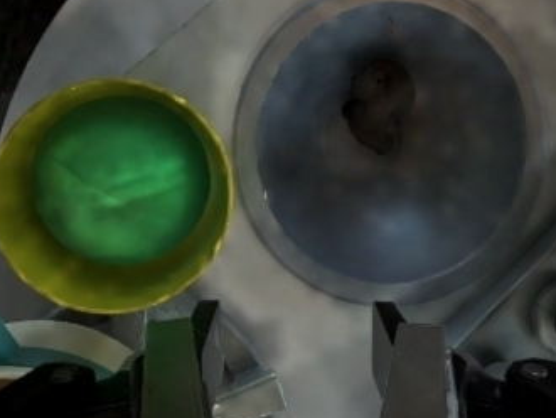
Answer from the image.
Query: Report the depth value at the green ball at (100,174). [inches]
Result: around 7.2 in
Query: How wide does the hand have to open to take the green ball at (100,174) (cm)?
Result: around 6.0 cm
